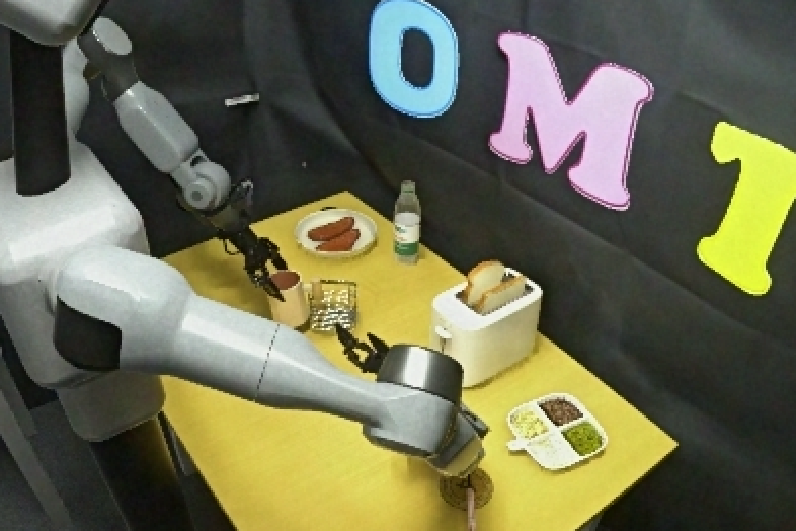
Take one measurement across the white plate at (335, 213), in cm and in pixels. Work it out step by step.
Physical size ≈ 21.5 cm
Edges: (296, 234), (376, 234)
Apparent size = 376 − 296 = 80 px
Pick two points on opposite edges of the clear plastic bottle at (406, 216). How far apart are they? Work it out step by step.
Physical size ≈ 21.6 cm
Edges: (404, 265), (409, 180)
Apparent size = √((409 − 404)² + (265 − 180)²) = 85 px
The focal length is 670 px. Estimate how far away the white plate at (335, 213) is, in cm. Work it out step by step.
Depth = focal length × physical size / apparent size = 670 × 21.5 / 80 = 180.1 cm
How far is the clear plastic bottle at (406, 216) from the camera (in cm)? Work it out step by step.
Depth = focal length × physical size / apparent size = 670 × 21.6 / 85 = 170.3 cm
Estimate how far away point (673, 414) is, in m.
1.471
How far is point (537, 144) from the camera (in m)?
1.352
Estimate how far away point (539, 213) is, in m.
1.453
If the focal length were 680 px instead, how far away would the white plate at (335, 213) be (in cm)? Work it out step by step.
Depth = focal length × physical size / apparent size = 680 × 21.5 / 80 = 182.8 cm
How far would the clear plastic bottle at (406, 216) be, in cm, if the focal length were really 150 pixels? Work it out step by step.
Depth = focal length × physical size / apparent size = 150 × 21.6 / 85 = 38.1 cm
